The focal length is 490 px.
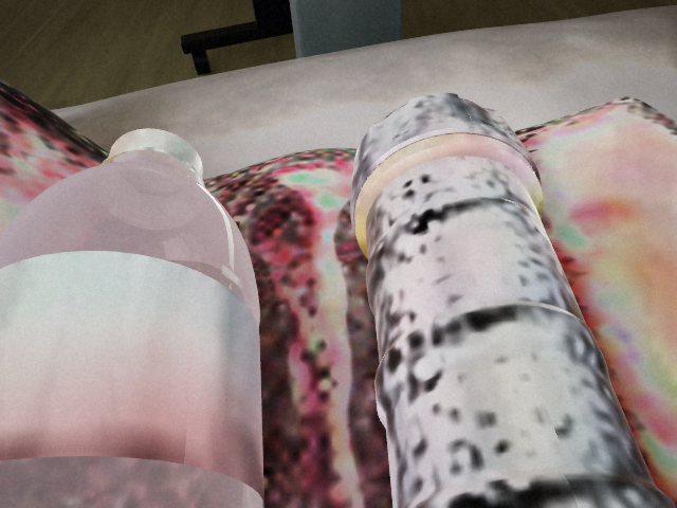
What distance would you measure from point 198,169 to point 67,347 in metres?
0.086

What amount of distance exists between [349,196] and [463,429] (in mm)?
107

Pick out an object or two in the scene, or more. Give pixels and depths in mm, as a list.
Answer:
- flashlight [505,372]: 76 mm

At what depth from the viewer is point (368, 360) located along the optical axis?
11.8 centimetres

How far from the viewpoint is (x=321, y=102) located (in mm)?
305

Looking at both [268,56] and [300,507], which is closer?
[300,507]

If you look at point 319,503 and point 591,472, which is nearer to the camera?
point 591,472

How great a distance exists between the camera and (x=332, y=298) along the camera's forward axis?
0.430 feet

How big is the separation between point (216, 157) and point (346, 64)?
0.377 feet

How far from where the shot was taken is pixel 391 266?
0.343ft

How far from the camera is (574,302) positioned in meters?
0.094

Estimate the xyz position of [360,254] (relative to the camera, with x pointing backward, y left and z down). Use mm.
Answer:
(-143, -6, 0)

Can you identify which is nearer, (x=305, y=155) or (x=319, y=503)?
(x=319, y=503)

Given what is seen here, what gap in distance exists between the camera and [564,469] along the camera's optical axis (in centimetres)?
6.5

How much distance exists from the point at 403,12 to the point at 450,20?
0.181m

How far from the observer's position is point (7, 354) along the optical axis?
7.4cm

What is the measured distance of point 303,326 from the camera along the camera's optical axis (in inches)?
4.99

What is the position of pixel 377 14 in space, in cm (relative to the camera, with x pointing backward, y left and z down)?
(-55.4, -4.4, -27.1)
